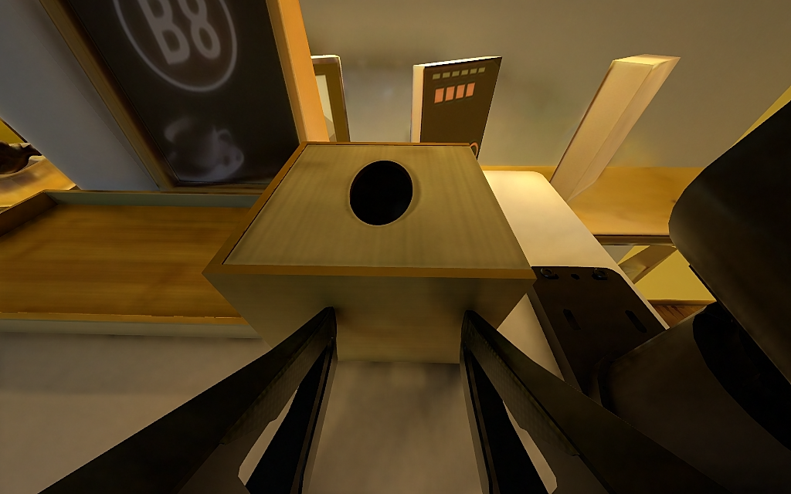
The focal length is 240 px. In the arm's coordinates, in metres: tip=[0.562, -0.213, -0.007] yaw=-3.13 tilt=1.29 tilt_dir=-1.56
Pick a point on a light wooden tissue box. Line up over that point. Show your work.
Light wooden tissue box: at (439, 220)
Going straight down, the gripper lands at: (396, 370)
Error right in the picture ≈ 0.018 m
Error up in the picture ≈ 0.035 m
Picture right, in the arm's axes = (cos(yaw), sin(yaw)) = (cos(-3.13), sin(-3.13)) = (-1.000, -0.012)
Picture up, in the arm's axes = (-sin(yaw), cos(yaw)) = (0.012, -1.000)
Move = error right * picture right + error up * picture up = 0.018 * (-1.000, -0.012) + 0.035 * (0.012, -1.000) = (-0.018, -0.035) m
Target = tip + move = (0.562, -0.213) + (-0.018, -0.035) = (0.544, -0.248) m
Length of the move = sqrt((-0.018)^2 + (-0.035)^2) = 0.039 m
Already lined up (within 0.02 m)? 0.039 >= 0.02, so no
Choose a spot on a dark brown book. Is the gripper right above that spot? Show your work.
Dark brown book: at (451, 105)
Going straight down, the gripper lands at: (396, 370)
Error right in the picture ≈ 0.078 m
Error up in the picture ≈ 0.358 m
Picture right, in the arm's axes = (cos(yaw), sin(yaw)) = (cos(-3.13), sin(-3.13)) = (-1.000, -0.012)
Picture up, in the arm's axes = (-sin(yaw), cos(yaw)) = (0.012, -1.000)
Move = error right * picture right + error up * picture up = 0.078 * (-1.000, -0.012) + 0.358 * (0.012, -1.000) = (-0.074, -0.359) m
Target = tip + move = (0.562, -0.213) + (-0.074, -0.359) = (0.488, -0.572) m
Length of the move = sqrt((-0.074)^2 + (-0.359)^2) = 0.367 m
Lined up (within 0.02 m)? 0.367 >= 0.02, so no
